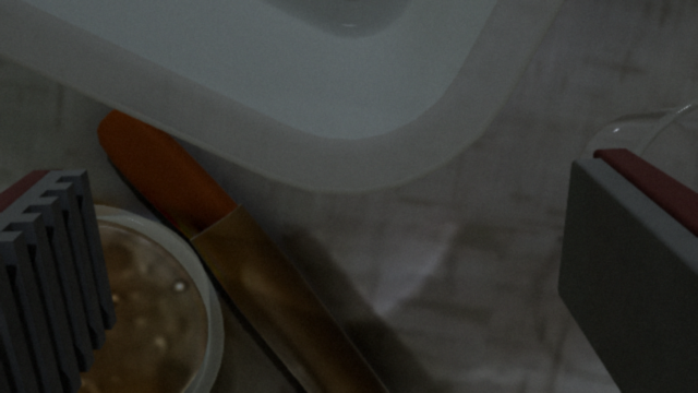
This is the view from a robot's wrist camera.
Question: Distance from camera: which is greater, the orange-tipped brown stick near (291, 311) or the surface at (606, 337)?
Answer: The orange-tipped brown stick near (291, 311)

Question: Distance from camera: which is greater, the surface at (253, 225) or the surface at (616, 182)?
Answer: The surface at (253, 225)

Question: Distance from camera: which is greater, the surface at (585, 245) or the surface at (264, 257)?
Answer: The surface at (264, 257)

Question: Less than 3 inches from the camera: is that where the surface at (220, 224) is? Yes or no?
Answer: No

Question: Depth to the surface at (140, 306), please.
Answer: 5.4 inches

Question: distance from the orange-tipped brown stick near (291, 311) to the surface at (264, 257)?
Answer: 0.6 inches

